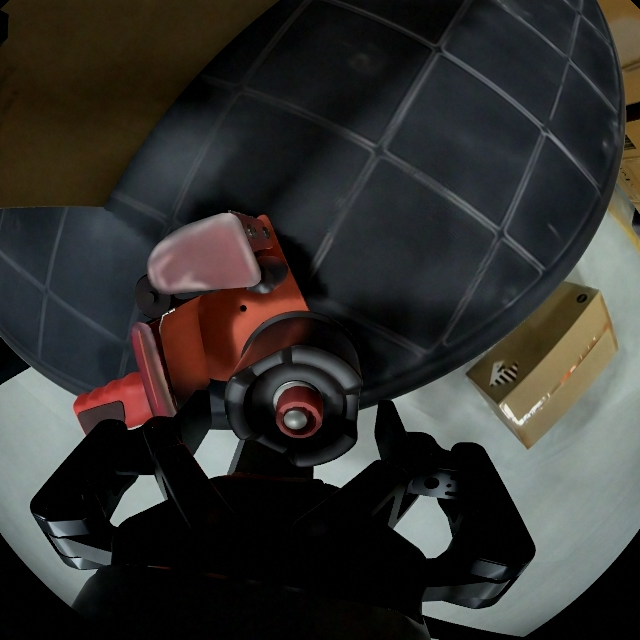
Operator: what is the distance from camera to point (602, 353) minus the distance to the red tape dispenser @ (318, 371)
[A] 559 millimeters [B] 839 millimeters
Robot: [A] 559 millimeters
Operator: Point (241, 97) is how far from the camera?
[A] 111 millimeters [B] 160 millimeters
Robot: [B] 160 millimeters
Operator: Please report the distance between the lens and the taped brown box @ (572, 322).
[A] 1447 millimeters [B] 696 millimeters
Robot: [B] 696 millimeters
Operator: Estimate the camera's range to point (478, 42).
[A] 142 millimeters [B] 70 millimeters
Robot: [A] 142 millimeters
Operator: How far apart, point to point, are the taped brown box @ (572, 322) and the red tape dispenser @ (318, 371)?
[A] 925 millimeters [B] 513 millimeters
Robot: [A] 925 millimeters
Operator: How much more distant from the viewpoint is point (515, 316) than point (331, 435)?
[A] 28 millimeters [B] 18 millimeters [C] 67 millimeters [D] 44 millimeters
Robot: [D] 44 millimeters
Operator: Let me know how far beyond point (188, 394) point (311, 296) sits along the viewing direction.
Robot: 27 millimeters
